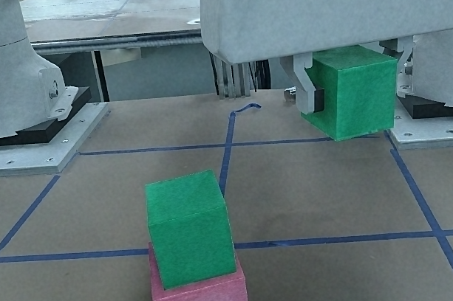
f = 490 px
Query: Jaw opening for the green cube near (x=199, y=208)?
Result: 1.8 inches
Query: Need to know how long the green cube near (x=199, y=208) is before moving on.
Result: 2.7 inches
